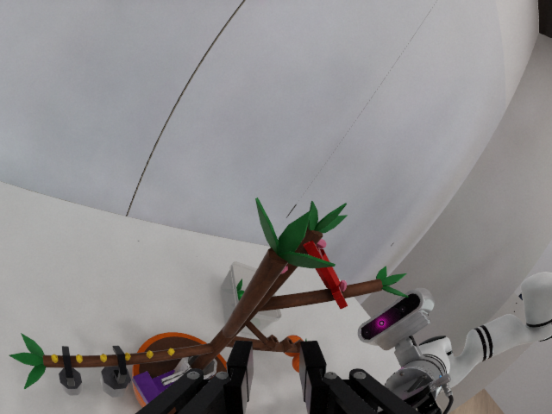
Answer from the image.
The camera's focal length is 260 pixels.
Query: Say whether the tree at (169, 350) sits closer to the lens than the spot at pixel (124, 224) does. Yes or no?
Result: yes
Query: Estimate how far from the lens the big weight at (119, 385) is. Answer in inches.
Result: approx. 6.3 inches
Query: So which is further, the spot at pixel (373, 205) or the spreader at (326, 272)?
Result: the spot at pixel (373, 205)
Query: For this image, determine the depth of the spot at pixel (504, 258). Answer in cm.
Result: approx. 108.5 centimetres
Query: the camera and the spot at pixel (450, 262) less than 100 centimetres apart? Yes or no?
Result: no
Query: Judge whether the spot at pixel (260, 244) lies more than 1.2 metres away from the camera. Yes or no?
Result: no
